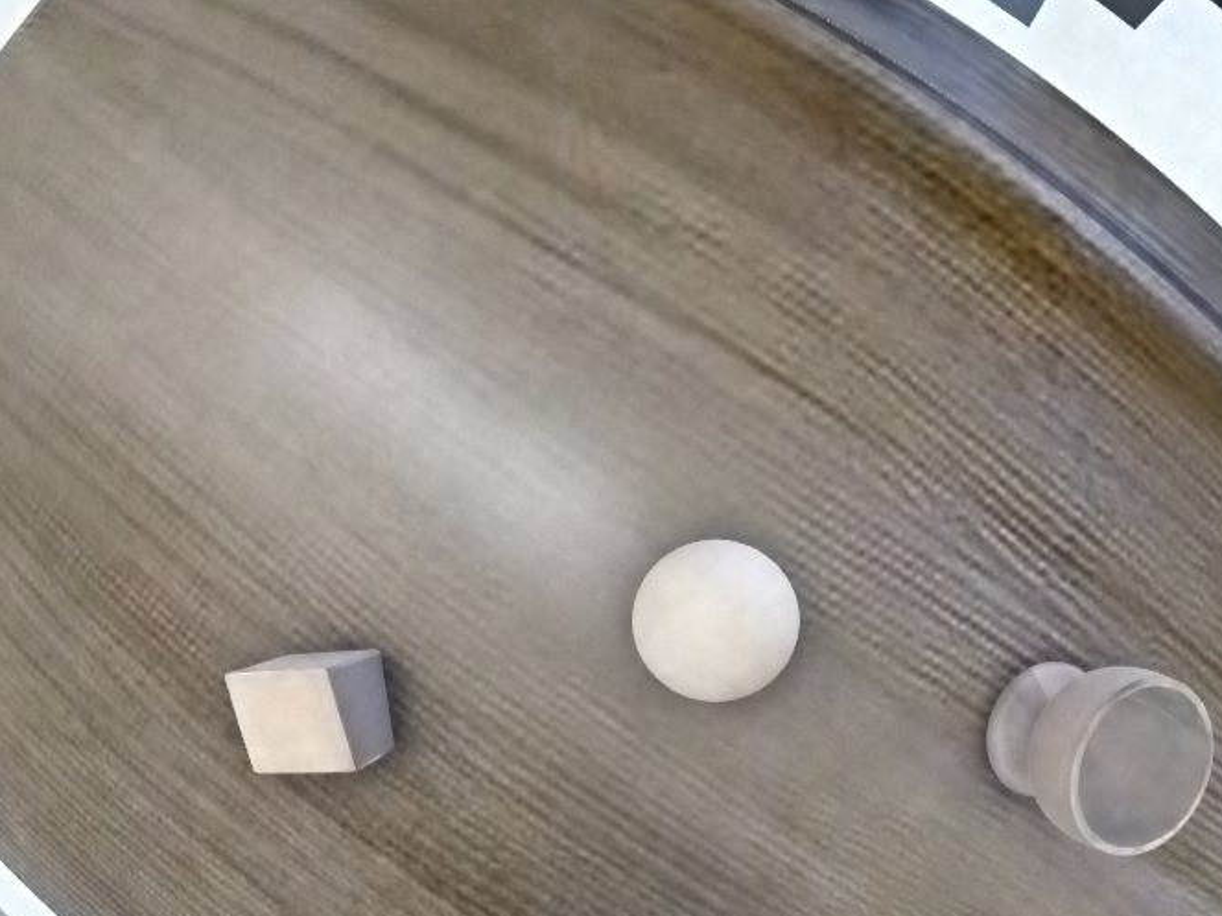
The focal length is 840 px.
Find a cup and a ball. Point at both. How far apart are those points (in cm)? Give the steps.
Cup: at (1141, 787), depth ≈ 19.3 cm
Ball: at (740, 627), depth ≈ 19.4 cm
Difference in the image plane ≈ 12.8 cm
Depth difference = 19.4 − 19.3 = 0.1 cm
Distance = √(difference in the image plane² + depth difference²) = √(12.8² + 0.1²) = 12.8 cm
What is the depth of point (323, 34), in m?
0.251
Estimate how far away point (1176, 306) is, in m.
0.243
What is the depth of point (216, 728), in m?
0.233
